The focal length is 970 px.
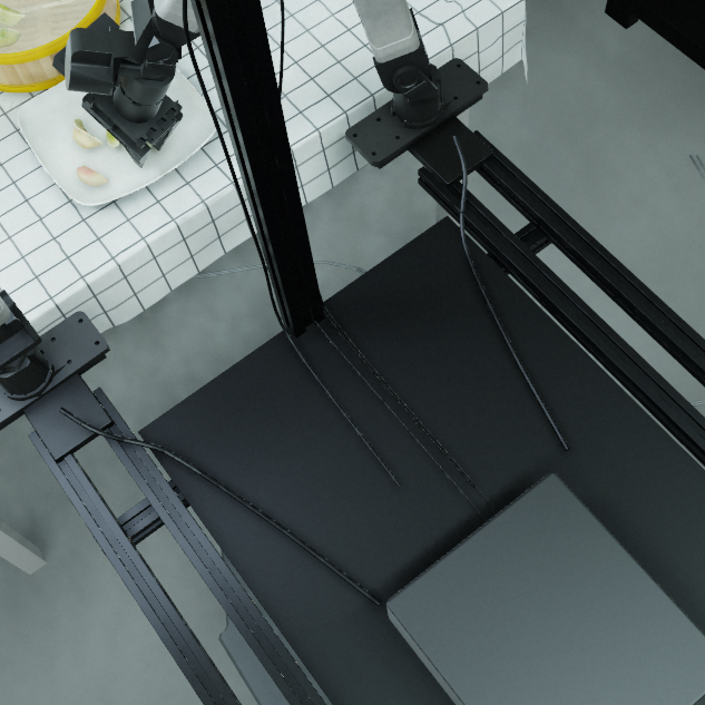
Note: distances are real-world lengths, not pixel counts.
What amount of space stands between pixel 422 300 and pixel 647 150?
1192 millimetres

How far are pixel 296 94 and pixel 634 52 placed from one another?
1.262 meters

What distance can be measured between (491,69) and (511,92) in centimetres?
85.1

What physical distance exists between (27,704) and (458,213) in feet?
3.951

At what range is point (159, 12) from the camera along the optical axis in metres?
1.035

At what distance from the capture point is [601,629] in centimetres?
96.1

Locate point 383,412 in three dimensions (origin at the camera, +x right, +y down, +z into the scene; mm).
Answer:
(37, 72, 1157)

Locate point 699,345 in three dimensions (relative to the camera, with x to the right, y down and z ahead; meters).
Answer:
(0.408, -0.008, 1.141)

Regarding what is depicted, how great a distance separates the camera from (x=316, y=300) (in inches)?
46.10

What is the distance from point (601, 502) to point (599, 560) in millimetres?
111

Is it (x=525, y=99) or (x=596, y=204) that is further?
(x=525, y=99)

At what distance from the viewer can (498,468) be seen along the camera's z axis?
43.94 inches

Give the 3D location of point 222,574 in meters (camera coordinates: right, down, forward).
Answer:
(-0.144, 0.244, 1.059)

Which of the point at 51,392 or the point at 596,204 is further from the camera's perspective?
the point at 596,204

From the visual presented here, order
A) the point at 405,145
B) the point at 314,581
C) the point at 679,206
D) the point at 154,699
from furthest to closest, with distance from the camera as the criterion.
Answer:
the point at 679,206 > the point at 154,699 > the point at 405,145 > the point at 314,581

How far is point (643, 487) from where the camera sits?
1.094 meters

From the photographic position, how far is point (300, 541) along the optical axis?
1087 mm

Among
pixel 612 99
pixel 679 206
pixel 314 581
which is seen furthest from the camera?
pixel 612 99

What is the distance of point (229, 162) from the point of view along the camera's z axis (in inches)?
35.73

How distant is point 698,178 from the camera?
7.046 ft

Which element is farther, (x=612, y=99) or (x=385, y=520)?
(x=612, y=99)

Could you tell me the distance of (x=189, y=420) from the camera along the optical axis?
3.841ft

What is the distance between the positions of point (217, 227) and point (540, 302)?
0.452 m
